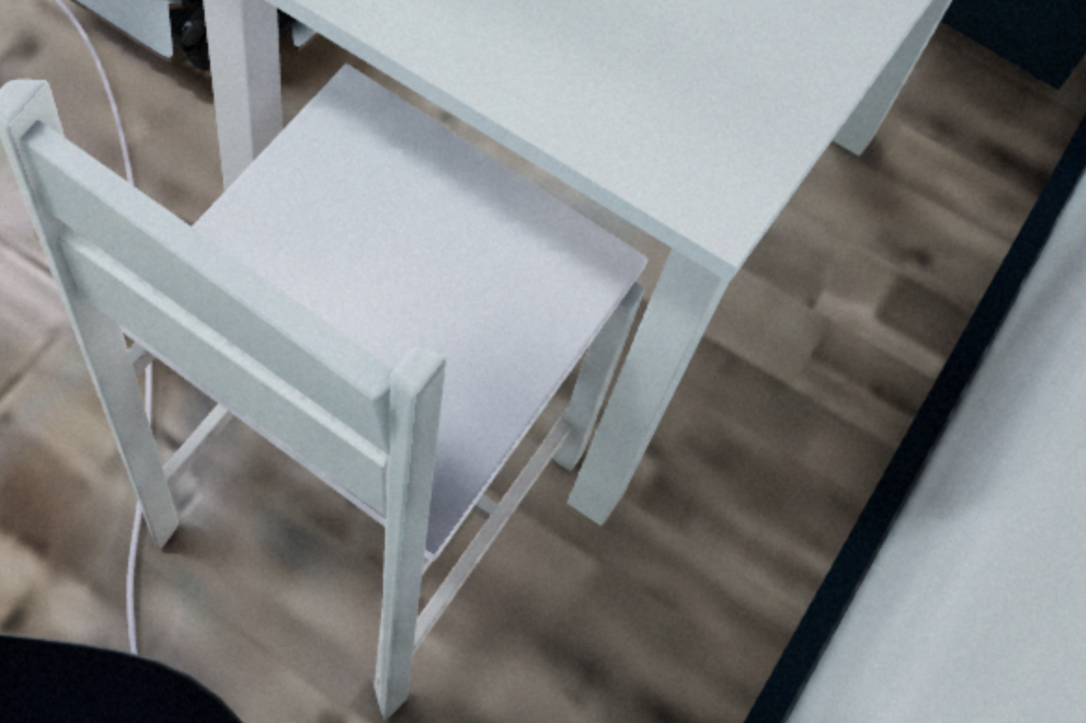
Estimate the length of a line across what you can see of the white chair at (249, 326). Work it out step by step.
True size ≈ 50.2 cm
Edges: (133, 488), (410, 104)
Apparent size = √((410 - 133)² + (488 - 104)²) = 473 px
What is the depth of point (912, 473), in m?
1.716
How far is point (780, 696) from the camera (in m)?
1.569
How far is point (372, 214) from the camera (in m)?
1.397
